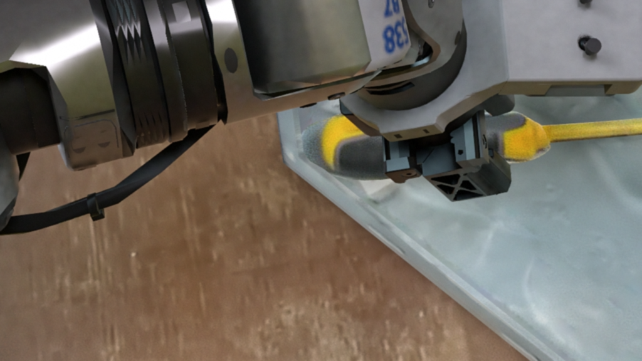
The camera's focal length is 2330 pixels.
Need the farther of the spot at pixel (116, 198) and the spot at pixel (434, 214) from the camera. Reply in plain English.
The spot at pixel (434, 214) is the more distant one.
Which is further off, the spot at pixel (116, 104) or the spot at pixel (463, 12)? Reply in plain English.
It would be the spot at pixel (463, 12).
ok so the spot at pixel (622, 178) and the spot at pixel (400, 68), which one is further away from the camera in this shot
Reply in plain English.
It would be the spot at pixel (622, 178).
camera to the spot at pixel (358, 109) distance pls
Reply in plain English.
0.866 m or so.
